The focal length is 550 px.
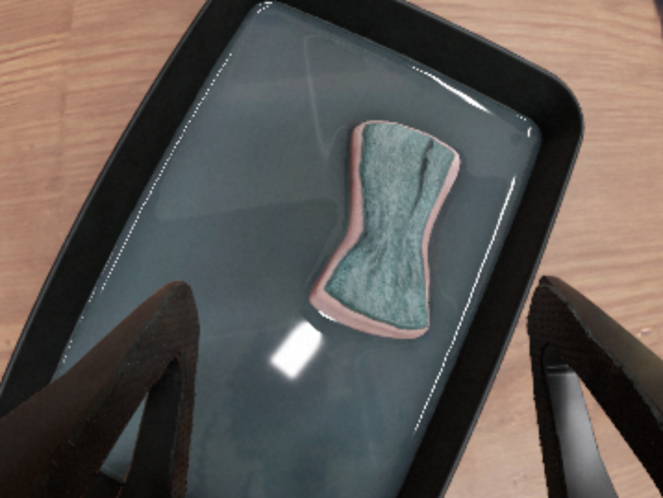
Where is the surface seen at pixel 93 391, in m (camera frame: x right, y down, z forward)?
(-0.032, 0.019, 0.068)

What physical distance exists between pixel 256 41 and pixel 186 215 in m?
0.096

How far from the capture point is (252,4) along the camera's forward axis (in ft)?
0.875

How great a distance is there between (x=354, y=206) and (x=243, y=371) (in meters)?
0.089

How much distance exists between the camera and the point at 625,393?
0.066 m

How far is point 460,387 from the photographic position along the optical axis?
22.9cm

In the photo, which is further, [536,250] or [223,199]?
[223,199]

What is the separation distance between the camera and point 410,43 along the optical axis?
0.852ft

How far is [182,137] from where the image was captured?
255 millimetres

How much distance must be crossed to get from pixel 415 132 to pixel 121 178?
0.431ft

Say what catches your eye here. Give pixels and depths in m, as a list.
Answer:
- sponge (363, 267): 0.237 m

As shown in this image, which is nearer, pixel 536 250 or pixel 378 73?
pixel 536 250

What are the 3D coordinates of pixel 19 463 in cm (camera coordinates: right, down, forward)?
(-3.6, 2.4, 5.3)

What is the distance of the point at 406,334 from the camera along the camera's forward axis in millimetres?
238

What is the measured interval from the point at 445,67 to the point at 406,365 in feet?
0.485

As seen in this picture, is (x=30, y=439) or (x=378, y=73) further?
(x=378, y=73)

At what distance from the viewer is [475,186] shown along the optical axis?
0.857 feet

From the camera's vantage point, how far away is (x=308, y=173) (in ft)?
0.841
